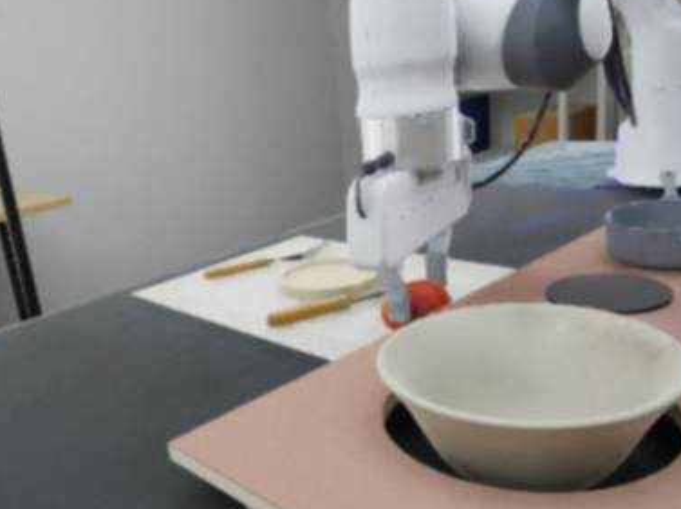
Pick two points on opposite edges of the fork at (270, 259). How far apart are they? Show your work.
True size ≈ 17.9 cm
Endpoints: (204, 276), (326, 246)
Size in pixels = √((326 − 204)² + (276 − 246)²) = 126 px
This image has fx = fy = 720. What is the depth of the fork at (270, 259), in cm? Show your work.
Distance from the camera = focal length × true size / size in pixels = 720 × 17.9 / 126 = 102.3 cm
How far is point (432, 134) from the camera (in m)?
0.60
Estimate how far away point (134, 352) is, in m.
0.76
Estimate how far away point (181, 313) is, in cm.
86.5
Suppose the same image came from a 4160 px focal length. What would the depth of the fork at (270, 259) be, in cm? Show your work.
Distance from the camera = focal length × true size / size in pixels = 4160 × 17.9 / 126 = 591.0 cm
